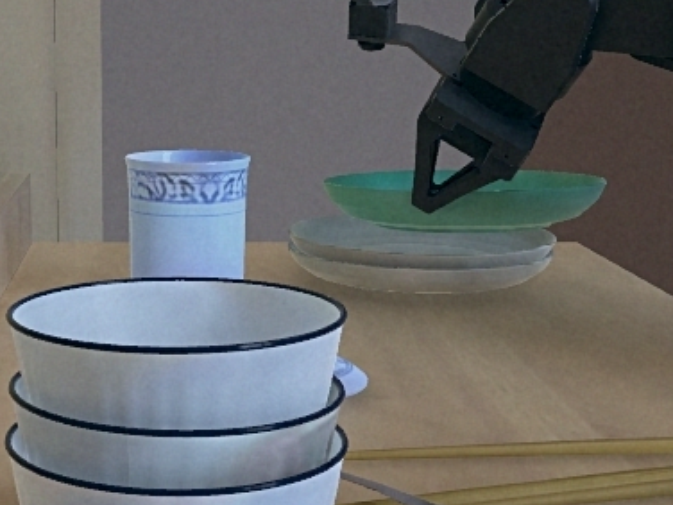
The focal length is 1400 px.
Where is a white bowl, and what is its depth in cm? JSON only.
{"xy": [170, 373], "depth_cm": 41.9}
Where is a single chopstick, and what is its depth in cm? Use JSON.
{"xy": [663, 445], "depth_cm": 64.8}
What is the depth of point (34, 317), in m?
0.491
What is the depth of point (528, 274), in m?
1.001
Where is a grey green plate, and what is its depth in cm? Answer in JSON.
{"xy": [339, 271], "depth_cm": 100.2}
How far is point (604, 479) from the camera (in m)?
0.600
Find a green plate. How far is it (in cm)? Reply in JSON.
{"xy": [373, 196], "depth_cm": 95.1}
